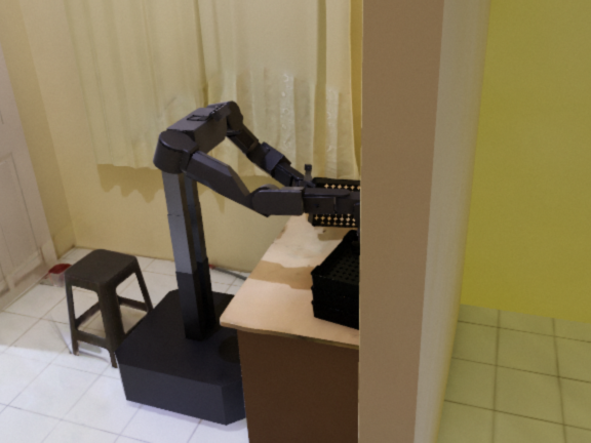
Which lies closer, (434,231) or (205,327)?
(434,231)

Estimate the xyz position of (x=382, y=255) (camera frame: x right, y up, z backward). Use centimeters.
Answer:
(15.6, -6.2, -108.2)

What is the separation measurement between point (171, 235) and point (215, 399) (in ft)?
2.247

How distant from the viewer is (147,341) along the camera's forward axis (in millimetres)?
2617

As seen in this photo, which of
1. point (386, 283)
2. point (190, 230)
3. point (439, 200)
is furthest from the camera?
point (190, 230)

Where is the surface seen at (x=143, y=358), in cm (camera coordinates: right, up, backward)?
(-64.9, -58.4, -252.0)

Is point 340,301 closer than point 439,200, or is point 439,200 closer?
point 439,200

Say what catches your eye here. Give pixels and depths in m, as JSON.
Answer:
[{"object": "crate", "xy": [320, 276], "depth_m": 1.864}, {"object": "dark brown plastic stool", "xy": [106, 267], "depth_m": 2.790}]

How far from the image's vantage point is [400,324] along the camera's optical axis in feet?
3.728

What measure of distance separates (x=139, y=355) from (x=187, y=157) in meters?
1.010

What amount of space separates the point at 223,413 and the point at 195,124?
1170 mm

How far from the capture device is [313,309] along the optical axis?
1.941 metres

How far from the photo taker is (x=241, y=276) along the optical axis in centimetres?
348.3

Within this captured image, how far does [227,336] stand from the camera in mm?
2630

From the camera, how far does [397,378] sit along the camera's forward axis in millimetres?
1198

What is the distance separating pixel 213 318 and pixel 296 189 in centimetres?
97.8

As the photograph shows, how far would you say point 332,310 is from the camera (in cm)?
189.6

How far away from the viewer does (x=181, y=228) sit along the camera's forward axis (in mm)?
2355
